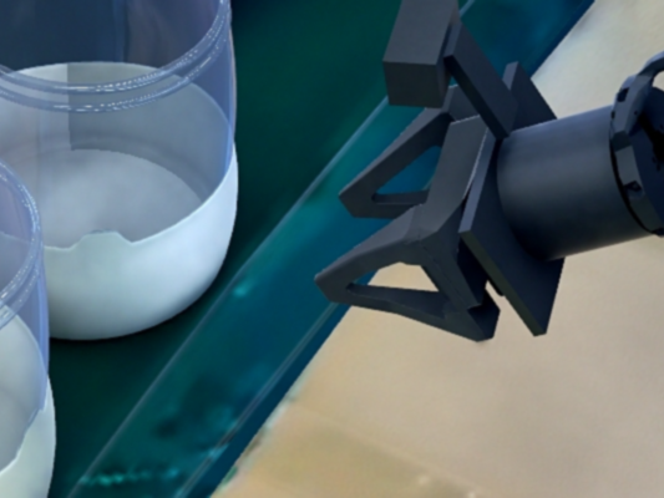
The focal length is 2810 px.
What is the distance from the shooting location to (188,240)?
1481mm

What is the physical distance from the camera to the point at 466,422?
146.7cm

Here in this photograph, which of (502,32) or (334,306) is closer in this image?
(334,306)

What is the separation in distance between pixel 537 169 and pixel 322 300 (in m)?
0.382

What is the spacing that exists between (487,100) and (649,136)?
71mm

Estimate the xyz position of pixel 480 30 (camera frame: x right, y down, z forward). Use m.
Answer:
(0.089, -0.132, 1.693)

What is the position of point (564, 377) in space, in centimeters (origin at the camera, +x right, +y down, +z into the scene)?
(12.4, 6.8, 149.3)

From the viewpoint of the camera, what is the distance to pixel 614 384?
1.492 meters

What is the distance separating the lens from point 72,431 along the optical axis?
1462mm

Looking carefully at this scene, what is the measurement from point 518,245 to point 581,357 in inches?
13.46

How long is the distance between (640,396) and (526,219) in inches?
13.56

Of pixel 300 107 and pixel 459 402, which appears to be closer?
pixel 459 402

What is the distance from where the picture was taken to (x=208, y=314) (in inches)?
59.61

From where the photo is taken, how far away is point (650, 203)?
1.134 meters

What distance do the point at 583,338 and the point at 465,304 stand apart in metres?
0.345

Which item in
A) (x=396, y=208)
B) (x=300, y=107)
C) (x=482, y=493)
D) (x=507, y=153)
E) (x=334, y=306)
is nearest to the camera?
(x=507, y=153)

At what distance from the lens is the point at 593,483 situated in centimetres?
144.1

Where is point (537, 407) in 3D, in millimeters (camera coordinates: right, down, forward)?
(108, 83, 1477)

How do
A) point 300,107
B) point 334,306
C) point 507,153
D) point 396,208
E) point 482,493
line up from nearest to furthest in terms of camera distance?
1. point 507,153
2. point 396,208
3. point 482,493
4. point 334,306
5. point 300,107

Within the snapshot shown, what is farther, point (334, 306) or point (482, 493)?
point (334, 306)

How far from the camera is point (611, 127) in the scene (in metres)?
1.134

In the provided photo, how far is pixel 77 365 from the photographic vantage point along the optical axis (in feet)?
4.908

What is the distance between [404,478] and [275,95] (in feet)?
1.021
